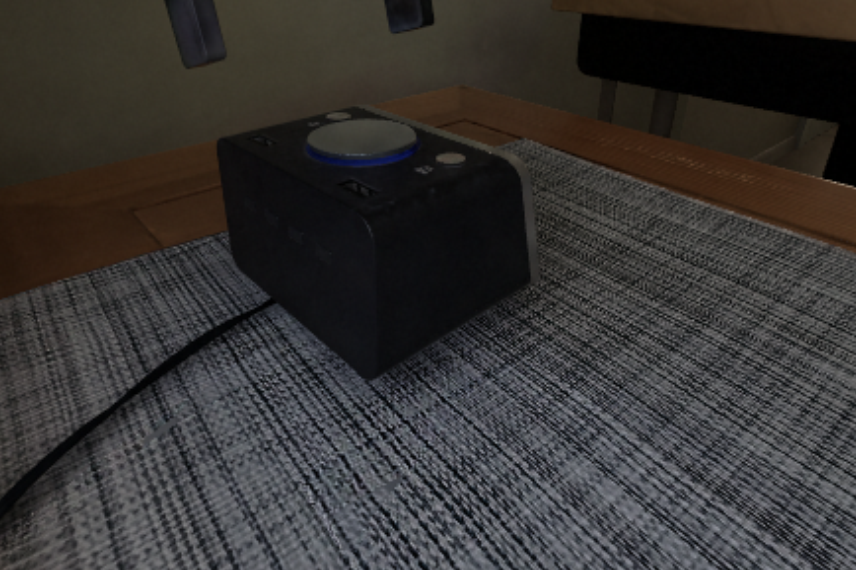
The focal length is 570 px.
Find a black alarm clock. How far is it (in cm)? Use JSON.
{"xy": [389, 235], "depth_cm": 15.8}
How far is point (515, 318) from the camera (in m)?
0.221
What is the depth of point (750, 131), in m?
1.826
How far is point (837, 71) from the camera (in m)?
0.404
